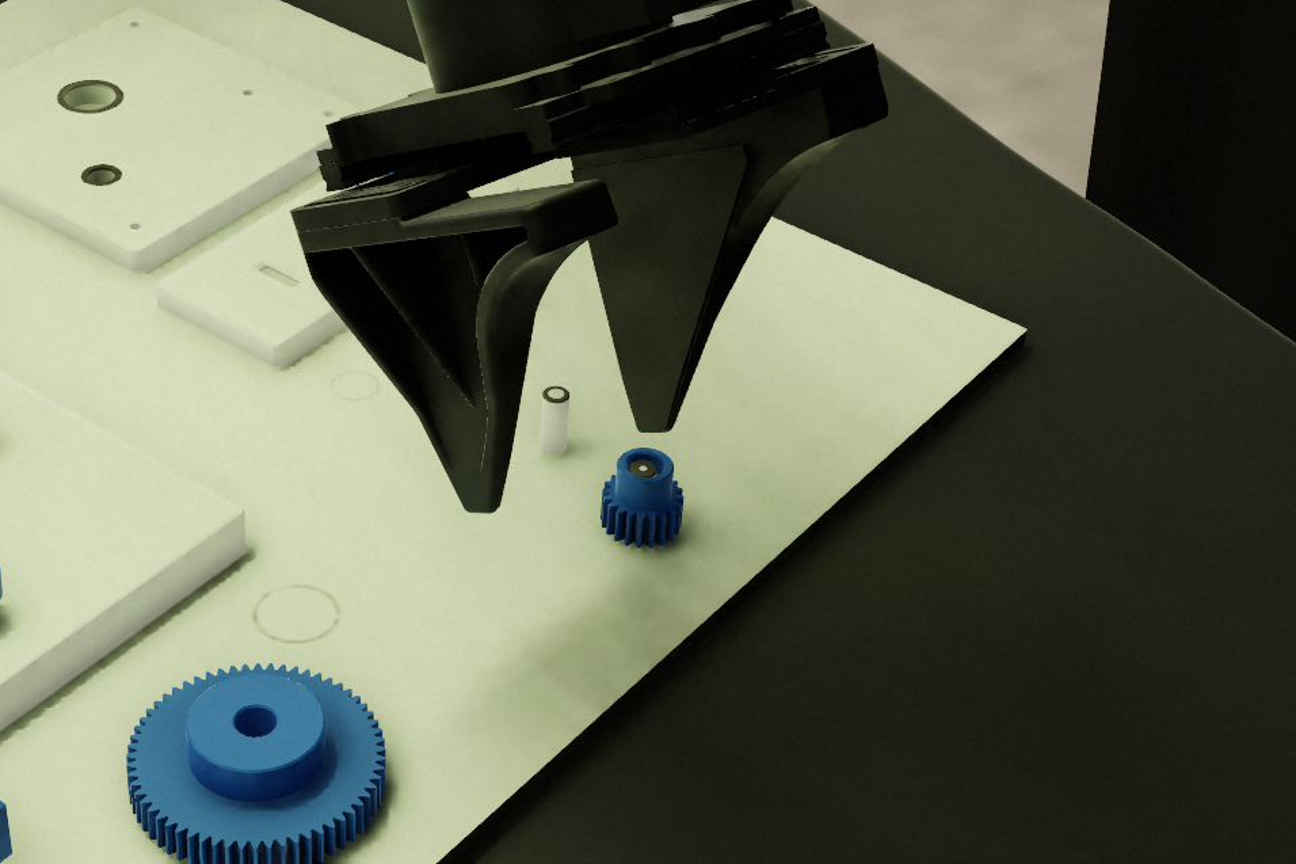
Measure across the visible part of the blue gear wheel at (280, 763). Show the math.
Real size ~ 6.2 cm
Edge pixels: (126, 763), (385, 763)
Size in pixels = 385 - 126 = 259 px
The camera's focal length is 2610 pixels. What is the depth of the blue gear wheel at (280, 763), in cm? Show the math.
Distance = focal length * real size / size in pixels = 2610 * 6.2 / 259 = 62.5 cm
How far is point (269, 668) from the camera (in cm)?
65.5
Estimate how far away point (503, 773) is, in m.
0.64
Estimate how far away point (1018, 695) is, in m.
0.69
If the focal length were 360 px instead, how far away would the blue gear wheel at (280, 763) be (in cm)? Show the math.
Distance = focal length * real size / size in pixels = 360 * 6.2 / 259 = 8.6 cm
